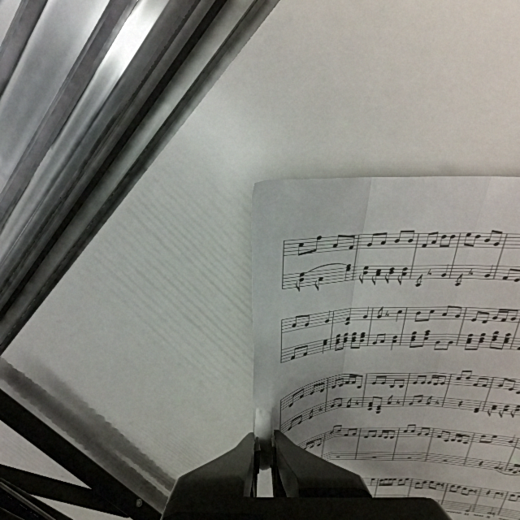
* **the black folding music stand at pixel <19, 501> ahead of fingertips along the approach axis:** 24mm
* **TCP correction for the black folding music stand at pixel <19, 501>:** Left 141mm / down 46mm
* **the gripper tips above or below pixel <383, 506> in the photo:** Above
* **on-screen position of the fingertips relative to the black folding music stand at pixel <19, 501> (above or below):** Above
